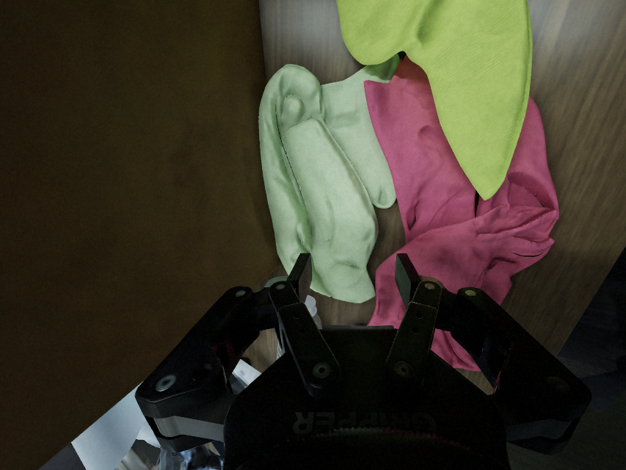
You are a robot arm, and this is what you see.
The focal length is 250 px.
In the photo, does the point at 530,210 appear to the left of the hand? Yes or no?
no
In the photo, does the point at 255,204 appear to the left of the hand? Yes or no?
yes
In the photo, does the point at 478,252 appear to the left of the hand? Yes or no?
no
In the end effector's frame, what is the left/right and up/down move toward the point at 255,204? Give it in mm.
left 104 millimeters / up 11 millimeters
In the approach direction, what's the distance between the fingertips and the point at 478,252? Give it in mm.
45 millimeters
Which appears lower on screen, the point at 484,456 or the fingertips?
the point at 484,456
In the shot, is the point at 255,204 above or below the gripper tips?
above
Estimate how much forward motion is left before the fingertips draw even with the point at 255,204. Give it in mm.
107 millimeters
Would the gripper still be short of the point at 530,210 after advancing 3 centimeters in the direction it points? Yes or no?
yes
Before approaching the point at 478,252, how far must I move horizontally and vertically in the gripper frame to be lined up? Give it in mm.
right 115 millimeters / down 16 millimeters
